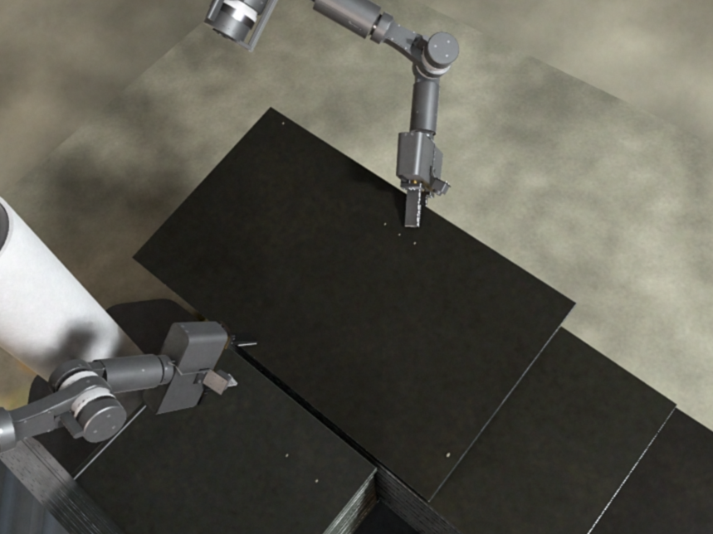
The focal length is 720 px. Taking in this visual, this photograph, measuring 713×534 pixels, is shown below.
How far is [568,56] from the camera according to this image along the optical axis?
2.290 m

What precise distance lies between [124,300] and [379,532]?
1.022m

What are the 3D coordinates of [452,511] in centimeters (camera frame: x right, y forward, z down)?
(14.6, 107.8, 37.0)

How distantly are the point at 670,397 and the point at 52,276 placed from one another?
1413 millimetres

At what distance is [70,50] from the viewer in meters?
2.483

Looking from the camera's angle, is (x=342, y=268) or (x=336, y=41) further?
(x=336, y=41)

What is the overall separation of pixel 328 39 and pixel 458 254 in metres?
1.429

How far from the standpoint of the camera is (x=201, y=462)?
1.141 metres

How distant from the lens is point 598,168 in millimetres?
2072

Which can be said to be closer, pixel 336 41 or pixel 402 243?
pixel 402 243

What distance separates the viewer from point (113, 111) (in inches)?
91.64

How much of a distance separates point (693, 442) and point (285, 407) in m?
0.645

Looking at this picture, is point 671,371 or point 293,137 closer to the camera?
point 293,137

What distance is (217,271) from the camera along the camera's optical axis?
1283mm

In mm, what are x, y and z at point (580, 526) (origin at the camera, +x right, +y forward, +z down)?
(333, 1053, 385)

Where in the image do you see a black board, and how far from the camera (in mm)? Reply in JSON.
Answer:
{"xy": [402, 320], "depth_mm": 1188}

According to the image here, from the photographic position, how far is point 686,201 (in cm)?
199.6

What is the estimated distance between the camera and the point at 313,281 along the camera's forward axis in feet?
4.079
